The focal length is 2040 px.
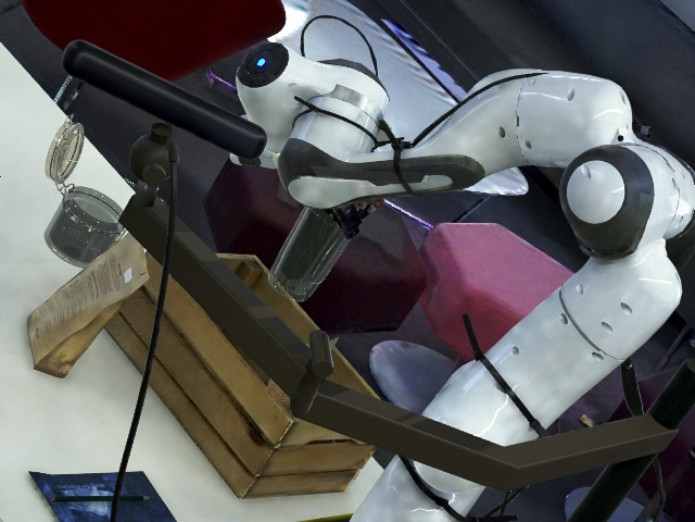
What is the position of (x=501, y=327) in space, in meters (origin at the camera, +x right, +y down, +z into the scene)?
(0.351, 0.153, 4.654)

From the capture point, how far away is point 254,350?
62.66 inches

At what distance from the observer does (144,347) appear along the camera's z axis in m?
2.818

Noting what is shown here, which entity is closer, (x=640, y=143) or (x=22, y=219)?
(x=640, y=143)

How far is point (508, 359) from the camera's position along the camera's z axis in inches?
89.88

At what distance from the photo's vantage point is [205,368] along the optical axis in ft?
8.997

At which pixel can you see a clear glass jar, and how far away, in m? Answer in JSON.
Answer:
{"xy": [89, 212], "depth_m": 3.031}

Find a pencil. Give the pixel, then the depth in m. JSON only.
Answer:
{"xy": [76, 498], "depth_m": 2.477}

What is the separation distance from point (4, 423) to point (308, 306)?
73.79 inches

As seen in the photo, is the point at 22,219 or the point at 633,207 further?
the point at 22,219

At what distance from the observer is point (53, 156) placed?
9.596 feet

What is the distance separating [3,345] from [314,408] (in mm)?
1181

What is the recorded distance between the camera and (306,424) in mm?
2670

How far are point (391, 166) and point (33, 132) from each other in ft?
3.531

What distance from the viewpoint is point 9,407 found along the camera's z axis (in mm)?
2584

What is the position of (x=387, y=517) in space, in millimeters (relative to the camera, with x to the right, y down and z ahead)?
(46, 299, 2379)

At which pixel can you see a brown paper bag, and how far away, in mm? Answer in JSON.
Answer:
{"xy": [72, 307], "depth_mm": 2702}

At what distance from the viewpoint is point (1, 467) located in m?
2.470

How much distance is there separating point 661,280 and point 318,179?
0.426 m

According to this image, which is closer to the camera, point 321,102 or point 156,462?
point 321,102
